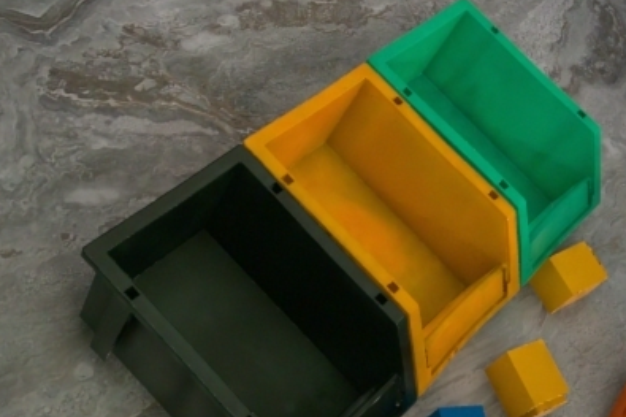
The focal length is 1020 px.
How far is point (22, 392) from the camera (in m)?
0.550
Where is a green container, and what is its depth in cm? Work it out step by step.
Position in the image: (450, 57)
Endpoints: (429, 19), (574, 228)
Span in the image = √((574 − 429)² + (228 − 19)²) = 254 px
Actual span ≈ 18.5 cm
Depth = focal length × actual span / span in the image = 1020 × 18.5 / 254 = 74.3 cm
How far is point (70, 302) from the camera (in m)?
0.588
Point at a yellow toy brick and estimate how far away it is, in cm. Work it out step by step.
Position in the image: (552, 278)
Endpoints: (537, 295), (596, 257)
Span in the image = √((596 − 537)² + (295 − 257)²) = 70 px
Actual span ≈ 5.1 cm
Depth = focal length × actual span / span in the image = 1020 × 5.1 / 70 = 74.3 cm
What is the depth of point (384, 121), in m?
0.681
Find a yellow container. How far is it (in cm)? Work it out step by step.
Position in the image: (373, 138)
Endpoints: (319, 92), (481, 325)
Span in the image = √((481 − 319)² + (325 − 92)²) = 284 px
Actual span ≈ 18.3 cm
Depth = focal length × actual span / span in the image = 1020 × 18.3 / 284 = 65.7 cm
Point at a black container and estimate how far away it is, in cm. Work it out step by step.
Position in the image: (298, 395)
Endpoints: (166, 410), (339, 247)
Span in the image = √((339 − 166)² + (410 − 247)²) = 238 px
Actual span ≈ 13.2 cm
Depth = focal length × actual span / span in the image = 1020 × 13.2 / 238 = 56.6 cm
